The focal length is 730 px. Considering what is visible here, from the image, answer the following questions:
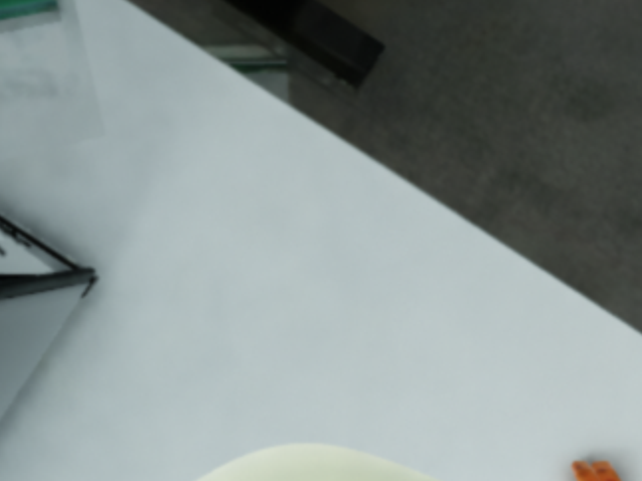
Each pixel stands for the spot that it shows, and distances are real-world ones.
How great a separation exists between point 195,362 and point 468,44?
930mm

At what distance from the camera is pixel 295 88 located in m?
1.133

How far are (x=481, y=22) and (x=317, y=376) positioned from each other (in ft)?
3.078

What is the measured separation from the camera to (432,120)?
1.139 metres

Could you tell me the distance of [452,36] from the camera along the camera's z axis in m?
1.156

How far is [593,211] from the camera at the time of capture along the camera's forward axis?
1.135 meters

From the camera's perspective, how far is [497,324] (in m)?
0.356

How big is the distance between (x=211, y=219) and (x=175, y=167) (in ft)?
0.101

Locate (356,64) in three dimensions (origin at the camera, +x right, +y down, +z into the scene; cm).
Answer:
(4.8, -24.2, 104.1)

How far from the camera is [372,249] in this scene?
35.7 centimetres

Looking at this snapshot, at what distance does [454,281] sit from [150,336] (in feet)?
0.491

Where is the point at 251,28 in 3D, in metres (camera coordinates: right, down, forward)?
(-0.108, -0.321, 1.141)

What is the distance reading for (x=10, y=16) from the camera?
0.358 metres

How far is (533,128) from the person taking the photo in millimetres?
1146

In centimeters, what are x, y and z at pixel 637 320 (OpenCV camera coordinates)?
(47.5, 12.4, 111.9)

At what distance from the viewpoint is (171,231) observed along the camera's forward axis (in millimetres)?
353

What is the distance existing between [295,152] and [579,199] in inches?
34.44

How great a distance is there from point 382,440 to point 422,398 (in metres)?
0.028
